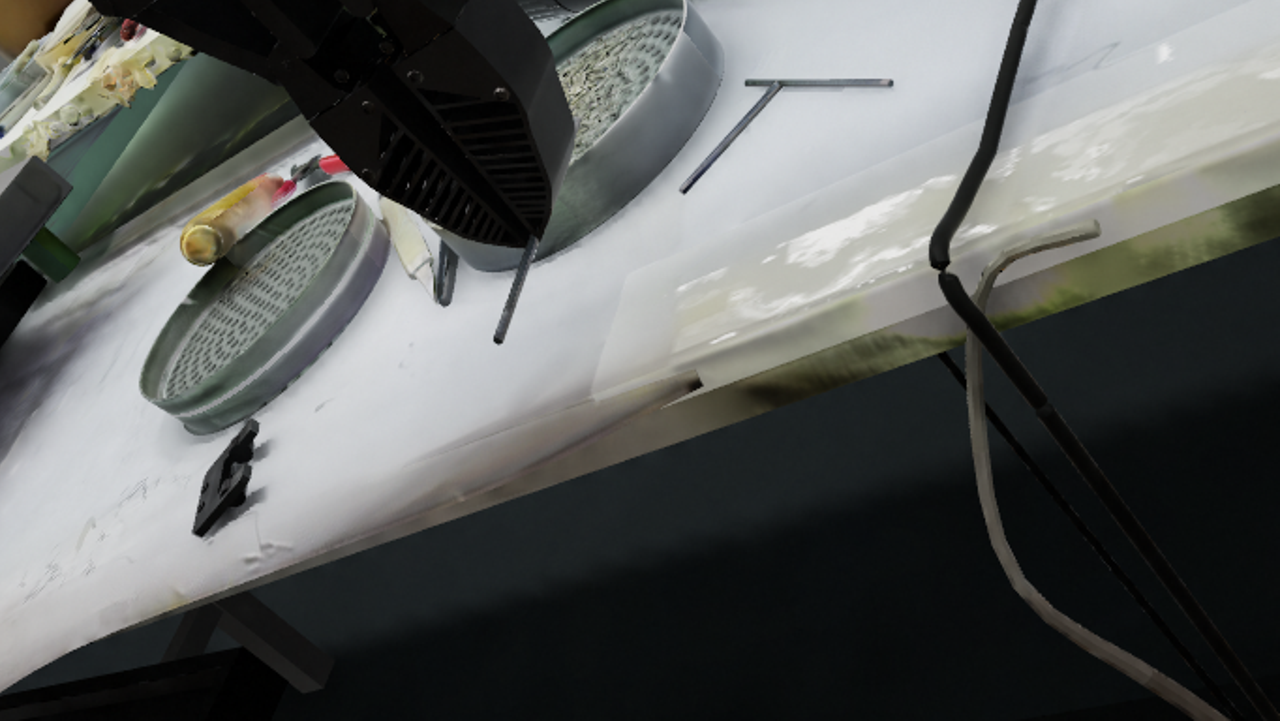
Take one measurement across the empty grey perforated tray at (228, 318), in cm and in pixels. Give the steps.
Real size ≈ 10.8 cm
Edges: (165, 412), (369, 208)
Size in the image = √((369 - 165)² + (412 - 208)²) = 288 px
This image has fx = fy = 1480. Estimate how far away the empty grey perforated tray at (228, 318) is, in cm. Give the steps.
Depth = focal length · real size / size in the image = 1480 · 10.8 / 288 = 55.5 cm
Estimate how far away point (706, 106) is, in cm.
46.5
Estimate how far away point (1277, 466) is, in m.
1.149
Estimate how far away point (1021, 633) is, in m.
1.200
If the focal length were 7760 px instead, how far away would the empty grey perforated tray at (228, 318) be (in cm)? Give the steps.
Depth = focal length · real size / size in the image = 7760 · 10.8 / 288 = 291.0 cm
